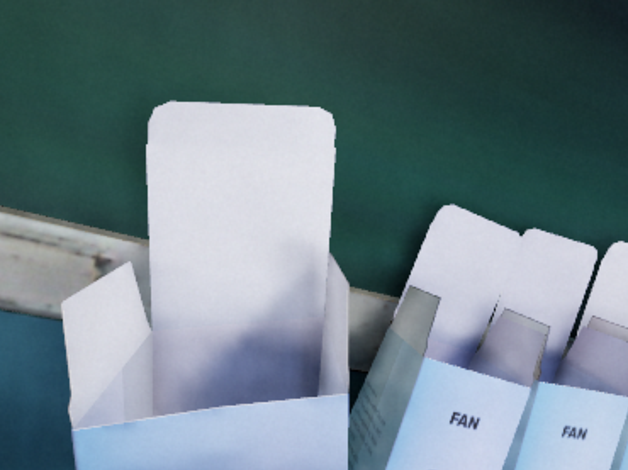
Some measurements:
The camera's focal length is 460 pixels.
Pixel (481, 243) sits twenty-six centimetres from the camera.
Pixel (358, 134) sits twenty-three centimetres from the camera.
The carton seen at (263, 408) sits ten centimetres from the camera.
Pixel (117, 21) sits eighteen centimetres from the camera.
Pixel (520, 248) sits twenty-seven centimetres from the camera.
